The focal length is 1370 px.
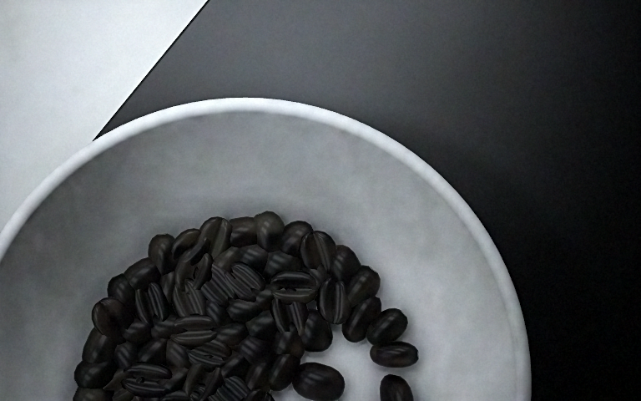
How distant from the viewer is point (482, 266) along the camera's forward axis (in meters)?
0.286

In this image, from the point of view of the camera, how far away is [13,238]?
0.279 m

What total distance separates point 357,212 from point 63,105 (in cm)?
13.3

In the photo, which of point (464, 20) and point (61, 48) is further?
point (61, 48)

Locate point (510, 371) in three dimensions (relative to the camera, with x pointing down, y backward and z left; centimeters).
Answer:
(3.5, -28.3, -3.9)

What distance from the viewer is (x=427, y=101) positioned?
1.107 feet

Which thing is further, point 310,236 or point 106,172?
point 310,236

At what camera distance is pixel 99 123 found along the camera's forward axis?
1.357 feet

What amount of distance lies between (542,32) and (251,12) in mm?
73

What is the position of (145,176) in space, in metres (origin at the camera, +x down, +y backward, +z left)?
(-0.005, -0.306, 0.039)

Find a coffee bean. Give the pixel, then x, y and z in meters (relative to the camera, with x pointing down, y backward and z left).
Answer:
(367, 286), at (0.020, -0.319, -0.011)

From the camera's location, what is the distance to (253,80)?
13.25 inches

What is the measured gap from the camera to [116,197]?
0.306 m

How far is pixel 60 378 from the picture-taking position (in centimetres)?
31.4

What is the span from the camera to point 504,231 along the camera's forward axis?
1.094 feet

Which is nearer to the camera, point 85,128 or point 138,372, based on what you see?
point 138,372

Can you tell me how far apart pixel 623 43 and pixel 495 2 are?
1.32 inches

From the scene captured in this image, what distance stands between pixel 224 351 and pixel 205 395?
0.011m
